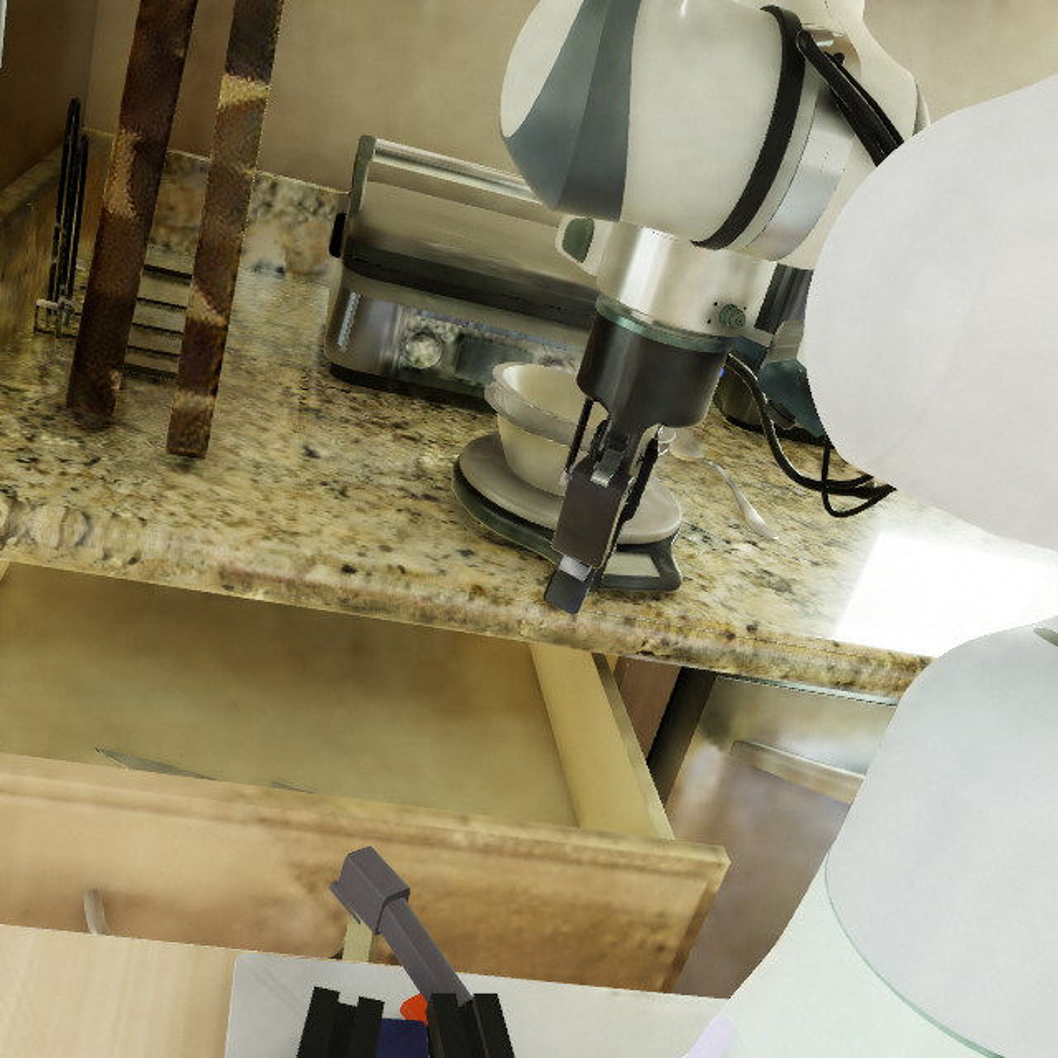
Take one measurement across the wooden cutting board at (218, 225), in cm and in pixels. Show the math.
Actual span ~ 2.6 cm
Edge pixels: (200, 223), (244, 230)
Apparent span = sqrt((244 - 200)**2 + (230 - 223)**2) = 45 px
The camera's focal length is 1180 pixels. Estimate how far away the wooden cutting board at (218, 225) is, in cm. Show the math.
Depth = focal length * actual span / apparent span = 1180 * 2.6 / 45 = 68.2 cm
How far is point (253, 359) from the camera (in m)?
0.993
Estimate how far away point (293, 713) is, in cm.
82.8
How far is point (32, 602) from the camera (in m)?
0.860
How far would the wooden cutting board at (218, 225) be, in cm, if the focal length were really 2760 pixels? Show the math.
Depth = focal length * actual span / apparent span = 2760 * 2.6 / 45 = 159.5 cm
